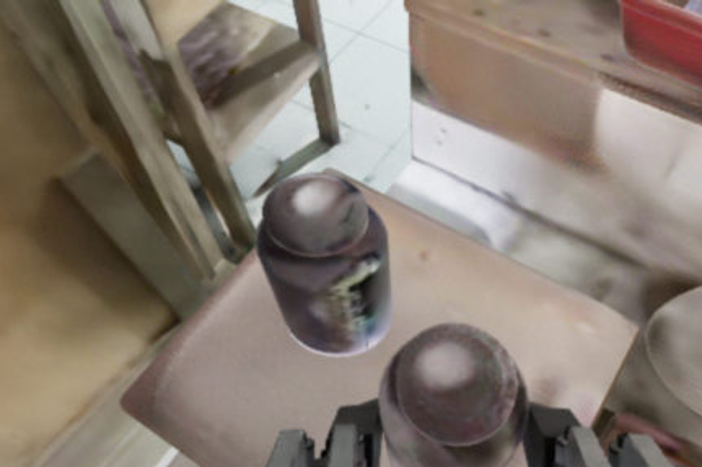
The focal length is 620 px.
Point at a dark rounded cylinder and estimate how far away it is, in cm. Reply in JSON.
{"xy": [466, 402], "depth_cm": 17.7}
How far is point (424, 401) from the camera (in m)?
0.178
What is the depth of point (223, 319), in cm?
29.8
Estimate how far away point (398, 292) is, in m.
0.303
